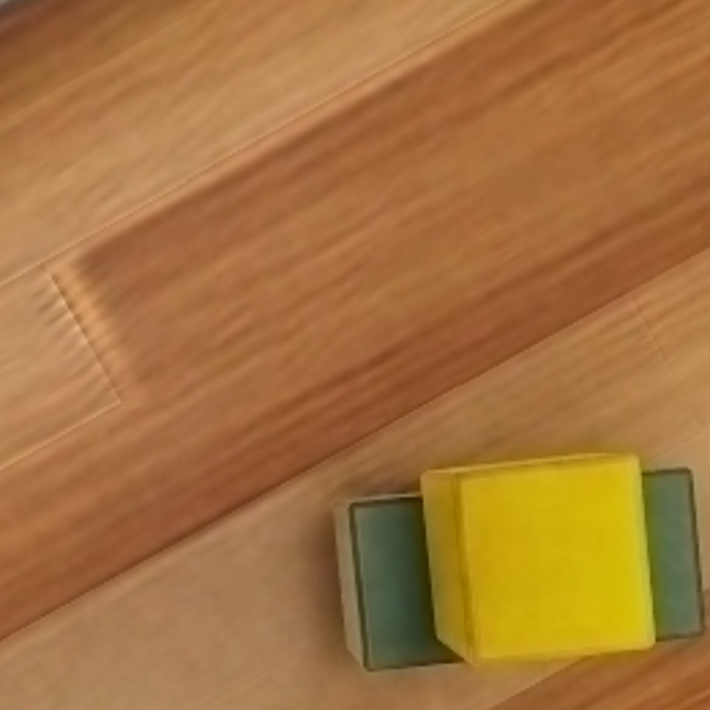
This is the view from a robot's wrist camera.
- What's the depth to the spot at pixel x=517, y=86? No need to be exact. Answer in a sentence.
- That's 10 in.
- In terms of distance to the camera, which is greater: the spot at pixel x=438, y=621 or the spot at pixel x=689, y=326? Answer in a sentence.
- The farther one is the spot at pixel x=689, y=326.
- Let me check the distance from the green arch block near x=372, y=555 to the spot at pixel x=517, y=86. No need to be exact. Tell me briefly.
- About 4 in, straight-line.
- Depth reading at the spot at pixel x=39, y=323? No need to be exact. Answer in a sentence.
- The spot at pixel x=39, y=323 sits about 9 in away.
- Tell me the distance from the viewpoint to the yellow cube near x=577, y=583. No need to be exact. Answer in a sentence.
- It's roughly 7 in from the lens.
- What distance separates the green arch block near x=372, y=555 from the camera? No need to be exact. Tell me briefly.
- Maybe 8 in.
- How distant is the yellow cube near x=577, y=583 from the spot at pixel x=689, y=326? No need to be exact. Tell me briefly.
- About 3 in apart.
